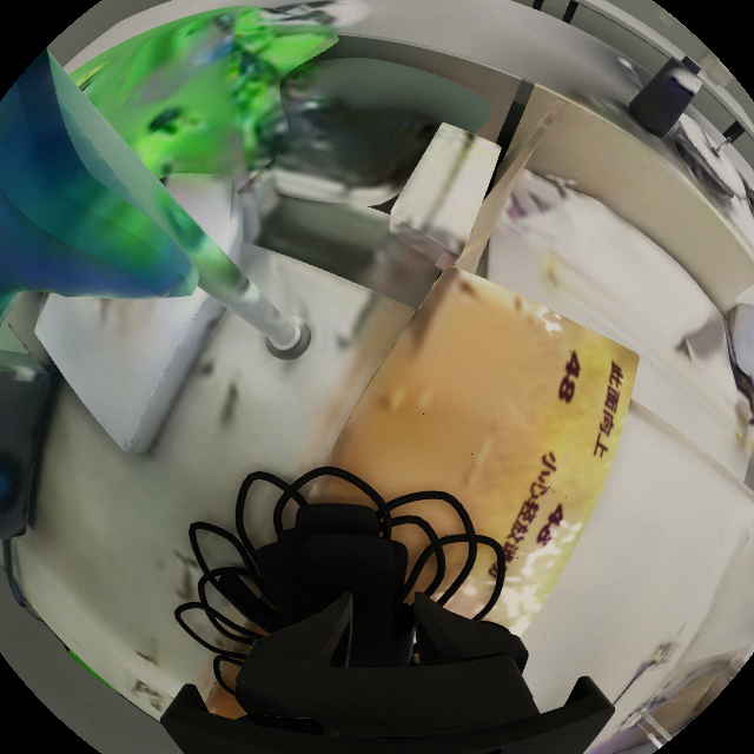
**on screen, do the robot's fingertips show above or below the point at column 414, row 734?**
above

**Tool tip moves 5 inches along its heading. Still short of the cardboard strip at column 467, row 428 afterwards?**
no

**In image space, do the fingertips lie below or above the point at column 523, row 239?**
below

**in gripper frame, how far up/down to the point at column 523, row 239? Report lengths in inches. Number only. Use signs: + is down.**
-11.2

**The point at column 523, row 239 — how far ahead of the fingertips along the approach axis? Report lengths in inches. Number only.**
7.7

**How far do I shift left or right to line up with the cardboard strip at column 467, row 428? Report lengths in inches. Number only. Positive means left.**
-2.0

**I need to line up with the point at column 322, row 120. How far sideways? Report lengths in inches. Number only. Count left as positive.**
+2.2

